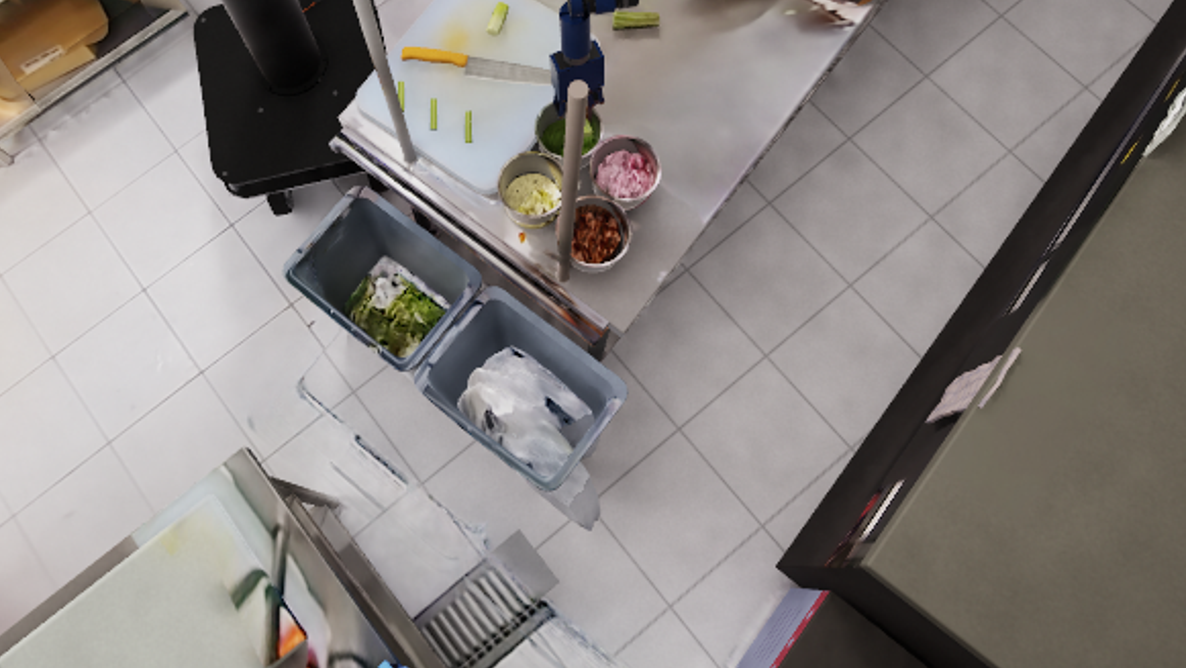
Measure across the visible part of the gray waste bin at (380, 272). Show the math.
Actual span ≈ 28.1 cm
Endpoints: (344, 328), (420, 227)
Apparent span = sqrt((420 - 344)^2 + (328 - 227)^2) = 126 px
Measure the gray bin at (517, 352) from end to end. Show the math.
Actual span ≈ 39.5 cm
Endpoints: (449, 329), (595, 449)
Apparent span = sqrt((595 - 449)^2 + (449 - 329)^2) = 189 px
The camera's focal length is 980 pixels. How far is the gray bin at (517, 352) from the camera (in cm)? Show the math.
Depth = focal length * actual span / apparent span = 980 * 39.5 / 189 = 204.8 cm
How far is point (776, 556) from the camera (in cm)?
240.8
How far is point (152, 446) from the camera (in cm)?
261.7
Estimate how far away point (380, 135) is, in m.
1.933
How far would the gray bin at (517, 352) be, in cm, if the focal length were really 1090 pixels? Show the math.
Depth = focal length * actual span / apparent span = 1090 * 39.5 / 189 = 227.8 cm
